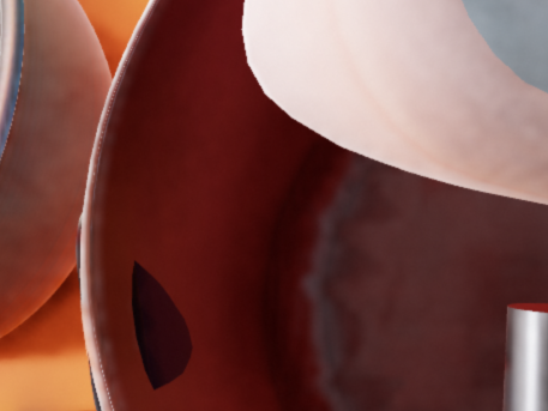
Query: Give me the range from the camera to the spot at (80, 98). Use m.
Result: 0.327
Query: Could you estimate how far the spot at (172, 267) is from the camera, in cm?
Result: 21.7
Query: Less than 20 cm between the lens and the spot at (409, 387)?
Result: no
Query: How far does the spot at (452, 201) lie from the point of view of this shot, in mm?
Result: 317
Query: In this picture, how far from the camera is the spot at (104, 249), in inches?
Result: 7.0
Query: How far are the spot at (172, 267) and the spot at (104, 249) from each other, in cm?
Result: 4.1
